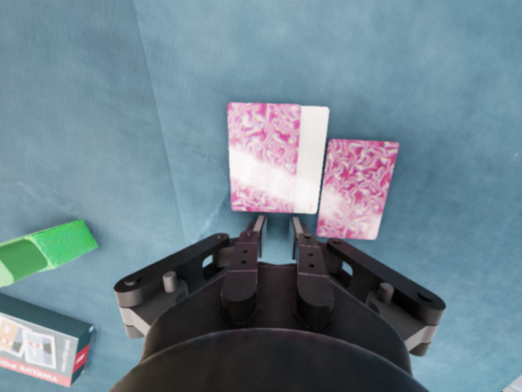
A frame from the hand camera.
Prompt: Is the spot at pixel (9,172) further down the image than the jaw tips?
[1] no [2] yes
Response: 1

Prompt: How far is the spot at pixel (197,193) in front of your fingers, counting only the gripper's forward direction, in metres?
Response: 0.008 metres.

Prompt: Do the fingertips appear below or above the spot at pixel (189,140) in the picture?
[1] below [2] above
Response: 1

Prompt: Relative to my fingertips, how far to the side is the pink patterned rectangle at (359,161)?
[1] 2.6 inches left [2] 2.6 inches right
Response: 2

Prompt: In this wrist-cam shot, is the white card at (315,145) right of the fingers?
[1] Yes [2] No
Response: 1

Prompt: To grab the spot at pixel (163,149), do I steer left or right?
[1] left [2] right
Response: 1

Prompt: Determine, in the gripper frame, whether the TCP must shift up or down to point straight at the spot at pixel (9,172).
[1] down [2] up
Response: 2

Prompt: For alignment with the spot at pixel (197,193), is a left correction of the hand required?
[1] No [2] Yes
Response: 2

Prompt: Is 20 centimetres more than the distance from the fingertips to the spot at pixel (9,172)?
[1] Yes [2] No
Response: 2

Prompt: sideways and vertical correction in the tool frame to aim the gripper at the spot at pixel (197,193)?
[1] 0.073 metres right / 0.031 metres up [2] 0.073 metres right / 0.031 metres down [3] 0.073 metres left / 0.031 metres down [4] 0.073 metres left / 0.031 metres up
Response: 4

